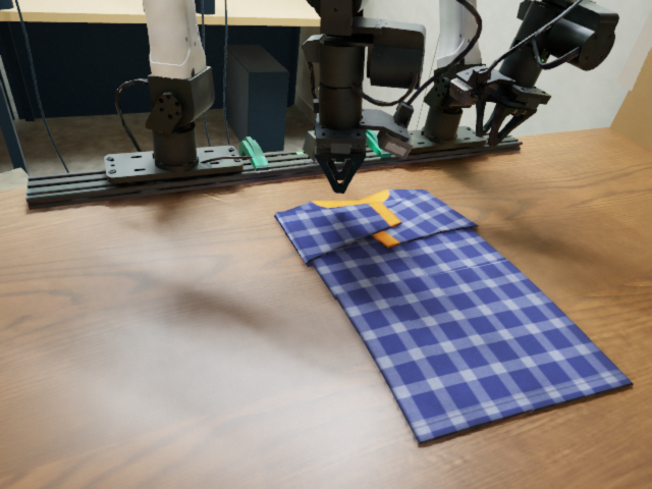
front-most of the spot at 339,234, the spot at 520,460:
the spot at 520,460
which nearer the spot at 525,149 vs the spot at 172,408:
the spot at 172,408
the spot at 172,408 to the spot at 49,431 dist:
0.101 m
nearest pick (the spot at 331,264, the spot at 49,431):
the spot at 49,431
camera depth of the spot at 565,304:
0.619 m
